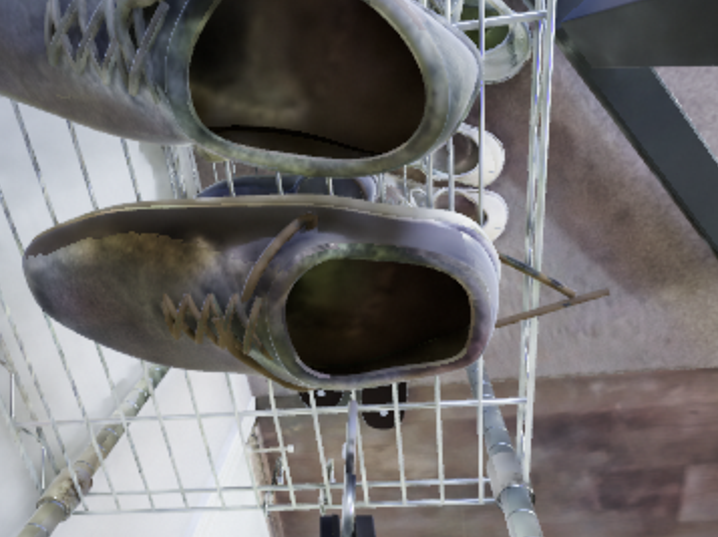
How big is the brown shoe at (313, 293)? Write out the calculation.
Real size ≈ 34.5 cm
Edge pixels: (30, 293), (609, 293)
Size in pixels = 609 - 30 = 579 px
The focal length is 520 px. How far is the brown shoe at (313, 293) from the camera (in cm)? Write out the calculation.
Depth = focal length · real size / size in pixels = 520 · 34.5 / 579 = 31.0 cm
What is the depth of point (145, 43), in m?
0.199
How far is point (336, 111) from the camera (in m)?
0.262
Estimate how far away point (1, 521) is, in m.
0.434
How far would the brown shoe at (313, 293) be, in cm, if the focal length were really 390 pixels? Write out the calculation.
Depth = focal length · real size / size in pixels = 390 · 34.5 / 579 = 23.2 cm
